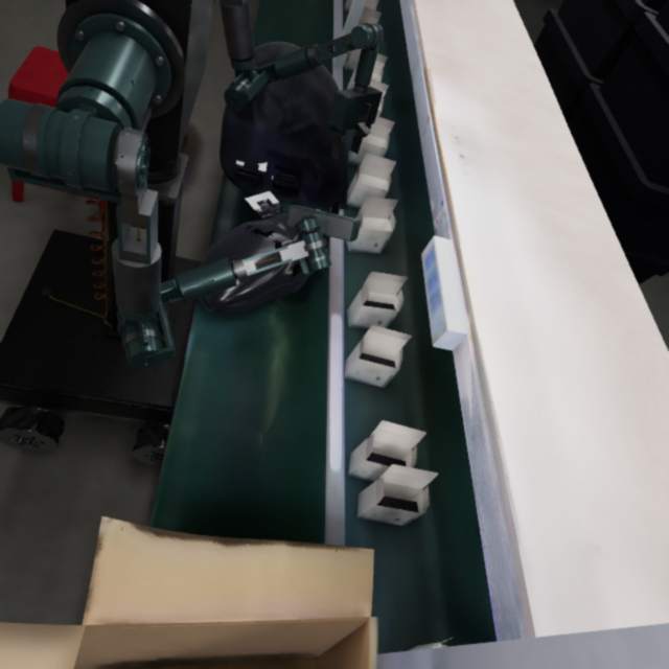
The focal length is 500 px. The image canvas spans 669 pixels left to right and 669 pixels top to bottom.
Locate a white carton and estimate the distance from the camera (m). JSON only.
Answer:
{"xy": [379, 207], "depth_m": 1.393}

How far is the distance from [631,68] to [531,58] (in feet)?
1.685

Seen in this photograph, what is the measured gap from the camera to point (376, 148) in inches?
64.58

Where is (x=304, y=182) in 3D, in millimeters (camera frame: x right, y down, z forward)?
(-92, -469, 1542)

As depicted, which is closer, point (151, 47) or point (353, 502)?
point (151, 47)

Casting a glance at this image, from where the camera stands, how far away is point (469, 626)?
3.208 feet

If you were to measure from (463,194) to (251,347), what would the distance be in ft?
1.883

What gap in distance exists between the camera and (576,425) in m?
0.679

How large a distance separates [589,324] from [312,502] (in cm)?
61.3

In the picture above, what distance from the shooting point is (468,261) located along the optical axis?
0.799 m

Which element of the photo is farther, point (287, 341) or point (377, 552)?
point (287, 341)

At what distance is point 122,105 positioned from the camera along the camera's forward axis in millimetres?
615

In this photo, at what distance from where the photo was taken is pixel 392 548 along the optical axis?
1013 mm

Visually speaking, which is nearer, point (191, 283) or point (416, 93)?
point (191, 283)

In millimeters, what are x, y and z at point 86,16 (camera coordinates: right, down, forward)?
(-320, -410, 645)

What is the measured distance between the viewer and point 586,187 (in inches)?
42.07

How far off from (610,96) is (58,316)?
191.8cm

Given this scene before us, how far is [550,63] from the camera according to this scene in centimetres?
208.8
